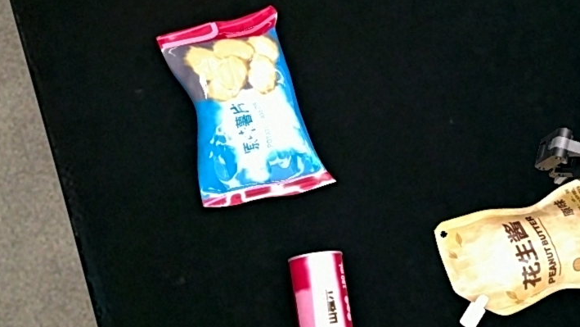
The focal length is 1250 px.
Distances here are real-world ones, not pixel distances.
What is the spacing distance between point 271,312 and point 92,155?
0.244m

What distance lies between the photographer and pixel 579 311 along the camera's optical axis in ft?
4.023

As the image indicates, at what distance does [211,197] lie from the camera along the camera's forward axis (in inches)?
49.17

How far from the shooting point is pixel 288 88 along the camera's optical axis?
1.256 metres

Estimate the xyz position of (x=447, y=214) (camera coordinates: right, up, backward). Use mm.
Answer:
(157, -51, -1251)

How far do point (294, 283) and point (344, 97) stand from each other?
0.668ft

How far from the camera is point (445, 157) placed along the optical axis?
4.142 feet

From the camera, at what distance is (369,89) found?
4.200 ft

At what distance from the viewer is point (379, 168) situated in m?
1.263

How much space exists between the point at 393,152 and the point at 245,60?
17.6 cm

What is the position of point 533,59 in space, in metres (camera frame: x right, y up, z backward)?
(0.249, 0.106, -1.280)

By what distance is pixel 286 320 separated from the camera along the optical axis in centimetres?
123.5

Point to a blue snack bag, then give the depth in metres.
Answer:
(237, 94), 1.244 metres

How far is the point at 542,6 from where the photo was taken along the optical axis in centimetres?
129.2

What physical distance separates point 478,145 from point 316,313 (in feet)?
0.799

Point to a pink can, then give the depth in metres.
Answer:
(325, 296), 1.186 metres
